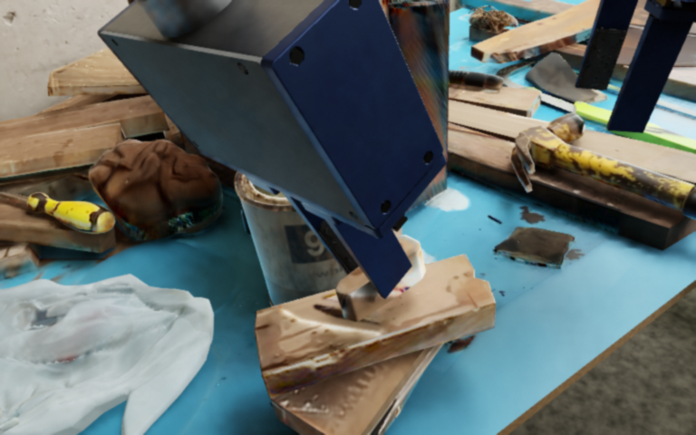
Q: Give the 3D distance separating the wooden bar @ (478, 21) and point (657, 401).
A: 892 mm
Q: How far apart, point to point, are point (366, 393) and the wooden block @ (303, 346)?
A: 48 mm
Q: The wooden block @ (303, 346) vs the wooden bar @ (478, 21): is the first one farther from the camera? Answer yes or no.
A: no
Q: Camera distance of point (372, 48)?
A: 174 mm
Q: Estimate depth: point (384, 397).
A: 328 mm
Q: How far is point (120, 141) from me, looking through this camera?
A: 652 mm
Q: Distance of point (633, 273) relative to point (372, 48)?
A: 383 mm
